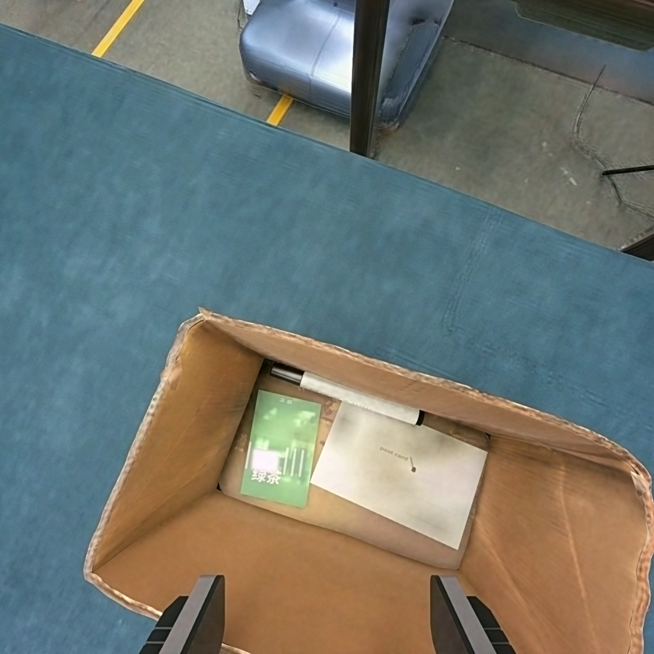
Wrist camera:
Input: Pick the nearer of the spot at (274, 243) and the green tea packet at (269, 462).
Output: green tea packet at (269, 462)
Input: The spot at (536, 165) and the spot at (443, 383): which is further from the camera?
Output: spot at (536, 165)
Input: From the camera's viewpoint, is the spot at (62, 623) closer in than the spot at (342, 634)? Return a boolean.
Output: False
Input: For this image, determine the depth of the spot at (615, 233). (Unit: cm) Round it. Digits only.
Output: 112
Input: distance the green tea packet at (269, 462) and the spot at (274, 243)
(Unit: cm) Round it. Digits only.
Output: 22
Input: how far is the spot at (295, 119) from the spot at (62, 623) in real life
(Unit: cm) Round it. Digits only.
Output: 143
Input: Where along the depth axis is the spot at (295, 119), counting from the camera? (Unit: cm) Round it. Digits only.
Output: 125
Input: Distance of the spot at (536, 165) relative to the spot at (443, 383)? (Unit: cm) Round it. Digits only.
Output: 138
